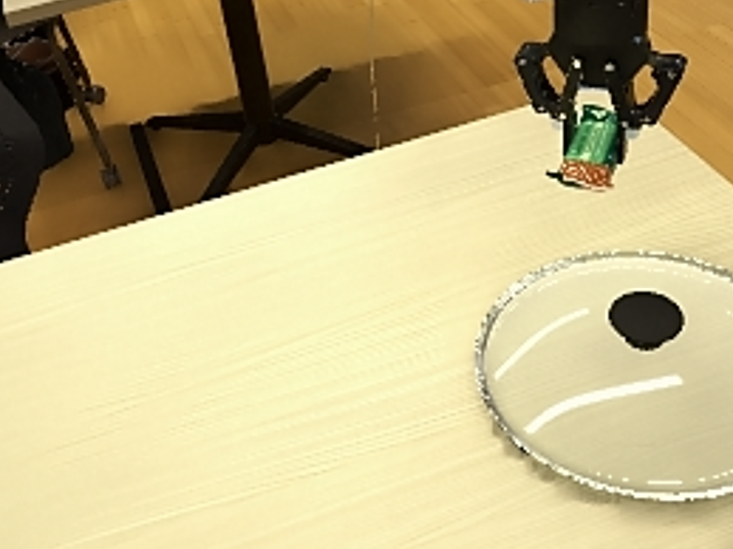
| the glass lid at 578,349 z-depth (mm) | 832 |
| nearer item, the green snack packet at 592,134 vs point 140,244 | green snack packet at 592,134 |
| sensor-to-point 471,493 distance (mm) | 783 |
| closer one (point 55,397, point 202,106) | point 55,397 |
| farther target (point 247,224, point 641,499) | point 247,224 |
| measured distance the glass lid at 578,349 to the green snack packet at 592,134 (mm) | 190 |
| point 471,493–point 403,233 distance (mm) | 324 |
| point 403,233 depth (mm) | 1025 |
